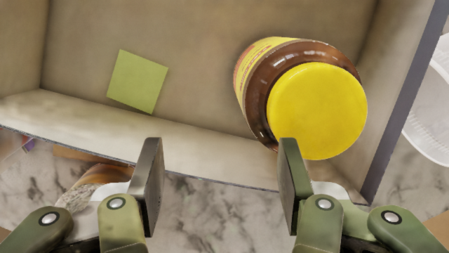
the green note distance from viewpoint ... 35 cm.
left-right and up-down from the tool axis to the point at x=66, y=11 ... Left 15 cm; up 1 cm.
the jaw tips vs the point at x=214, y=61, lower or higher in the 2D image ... Lower.
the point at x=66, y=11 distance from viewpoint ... 34 cm.
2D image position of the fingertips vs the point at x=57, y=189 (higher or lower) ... Higher.
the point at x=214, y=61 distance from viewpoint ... 35 cm.
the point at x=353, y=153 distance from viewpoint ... 32 cm.
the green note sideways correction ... Left 9 cm.
